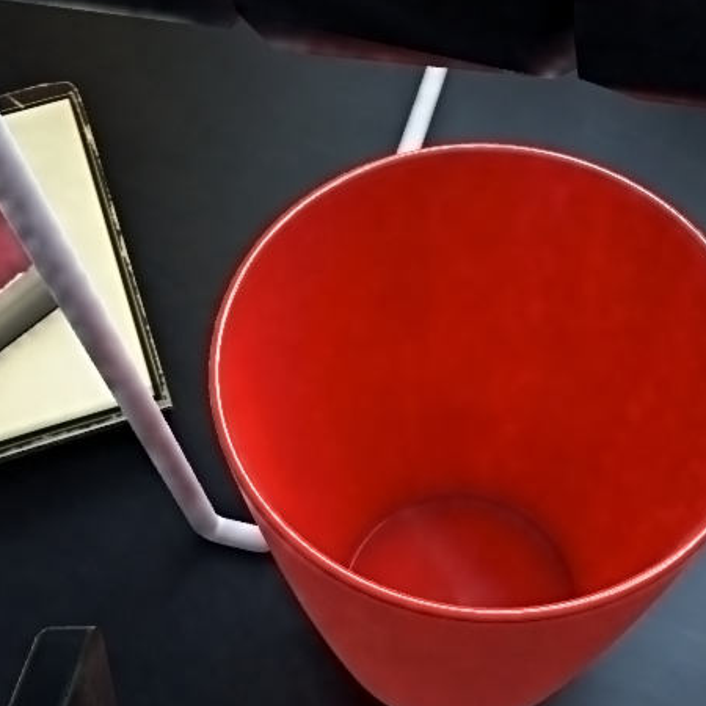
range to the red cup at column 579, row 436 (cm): 21.5
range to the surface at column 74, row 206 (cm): 28.0
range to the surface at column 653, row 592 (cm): 14.1
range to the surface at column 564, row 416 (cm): 21.5
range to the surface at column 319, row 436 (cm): 20.8
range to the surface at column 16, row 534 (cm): 25.2
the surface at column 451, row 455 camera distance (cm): 23.8
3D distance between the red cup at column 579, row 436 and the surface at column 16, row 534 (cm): 12.8
